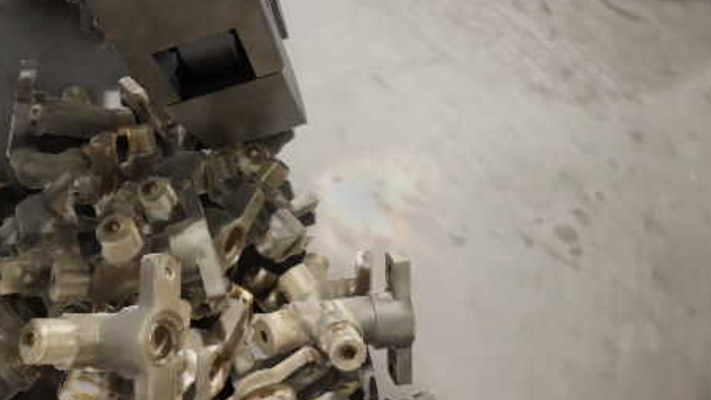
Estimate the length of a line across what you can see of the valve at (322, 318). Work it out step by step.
Actual span ≈ 4.2 cm
Endpoints: (256, 318), (415, 318)
Span in the image = 415 − 256 = 159 px
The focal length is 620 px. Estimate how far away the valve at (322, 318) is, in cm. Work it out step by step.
Distance = focal length × actual span ÷ span in the image = 620 × 4.2 ÷ 159 = 16.4 cm
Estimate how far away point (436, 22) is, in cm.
29.2
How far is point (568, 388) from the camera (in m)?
0.21
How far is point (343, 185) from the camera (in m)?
0.24
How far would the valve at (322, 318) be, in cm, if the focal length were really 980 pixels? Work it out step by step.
Distance = focal length × actual span ÷ span in the image = 980 × 4.2 ÷ 159 = 25.9 cm
